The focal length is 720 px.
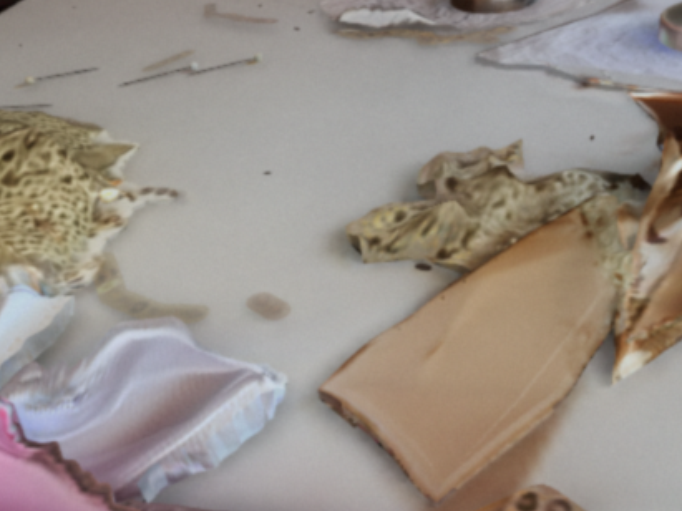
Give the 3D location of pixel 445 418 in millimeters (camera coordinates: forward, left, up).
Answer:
(214, -32, -50)

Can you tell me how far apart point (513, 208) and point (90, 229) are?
0.196 meters

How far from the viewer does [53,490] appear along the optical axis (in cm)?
18.5

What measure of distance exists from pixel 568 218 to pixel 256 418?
0.155 metres

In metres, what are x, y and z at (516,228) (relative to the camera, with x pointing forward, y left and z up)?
(0.297, -0.074, 0.011)

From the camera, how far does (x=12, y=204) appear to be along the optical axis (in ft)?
1.082

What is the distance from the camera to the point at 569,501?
7.33 inches

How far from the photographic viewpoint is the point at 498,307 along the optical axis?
10.04 inches

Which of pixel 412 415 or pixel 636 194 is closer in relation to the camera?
pixel 412 415

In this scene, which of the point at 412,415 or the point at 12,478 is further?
the point at 412,415

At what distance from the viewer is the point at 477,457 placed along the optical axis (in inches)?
7.98

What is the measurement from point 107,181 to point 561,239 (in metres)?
0.233

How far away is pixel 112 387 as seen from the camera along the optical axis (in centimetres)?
24.2

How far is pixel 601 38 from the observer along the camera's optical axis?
461mm

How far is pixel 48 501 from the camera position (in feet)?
0.598

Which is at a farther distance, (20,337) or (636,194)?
(636,194)

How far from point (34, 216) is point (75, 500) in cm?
17.9
